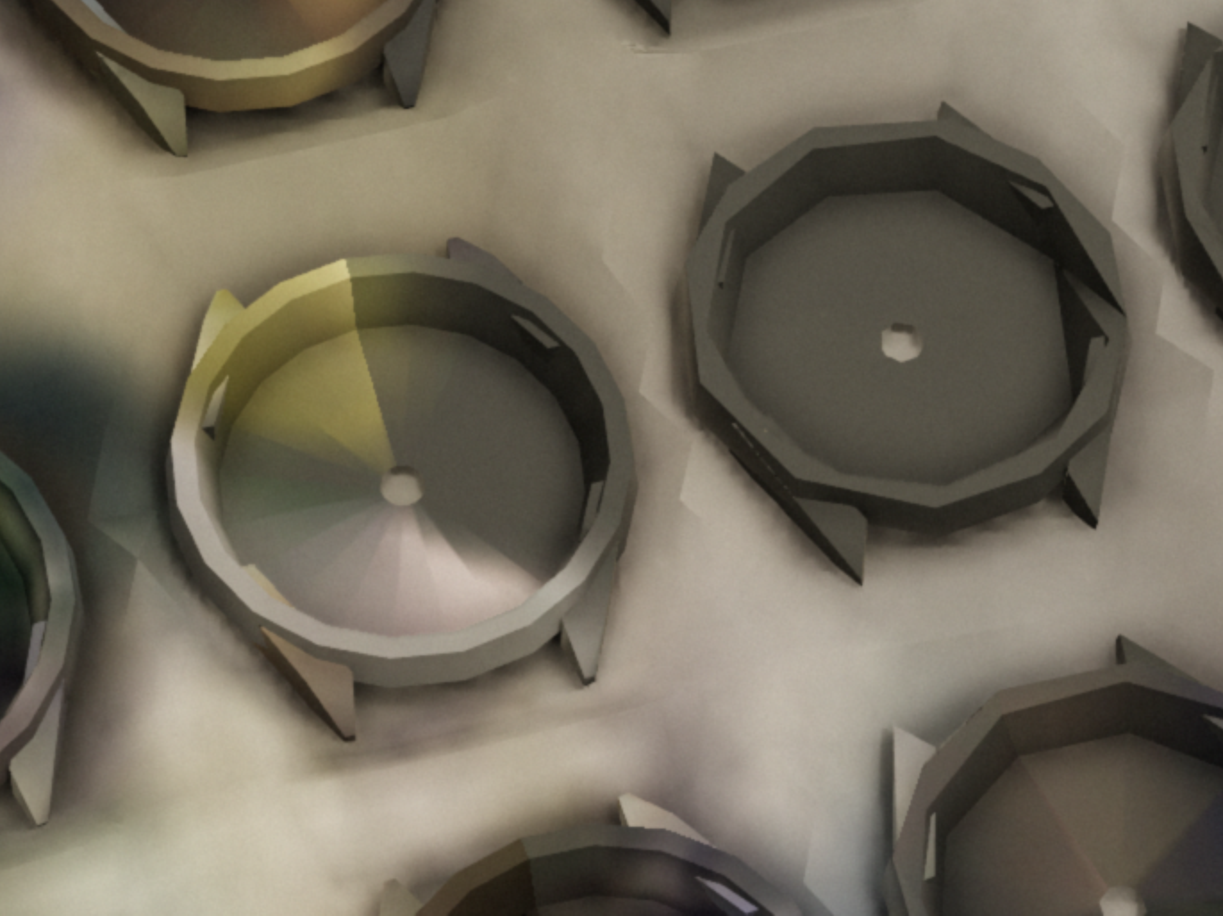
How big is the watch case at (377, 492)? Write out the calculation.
Physical size ~ 4.6 cm
Opposite edges: (176, 540), (631, 432)
Size in the image = sqrt((631 - 176)**2 + (540 - 432)**2) = 468 px
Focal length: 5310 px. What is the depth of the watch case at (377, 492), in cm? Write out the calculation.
Depth = focal length * physical size / size in the image = 5310 * 4.6 / 468 = 52.2 cm
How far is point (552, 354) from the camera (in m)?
0.530
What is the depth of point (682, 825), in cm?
50.5
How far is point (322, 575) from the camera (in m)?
0.521
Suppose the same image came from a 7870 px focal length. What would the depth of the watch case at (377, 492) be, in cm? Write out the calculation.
Depth = focal length * physical size / size in the image = 7870 * 4.6 / 468 = 77.4 cm
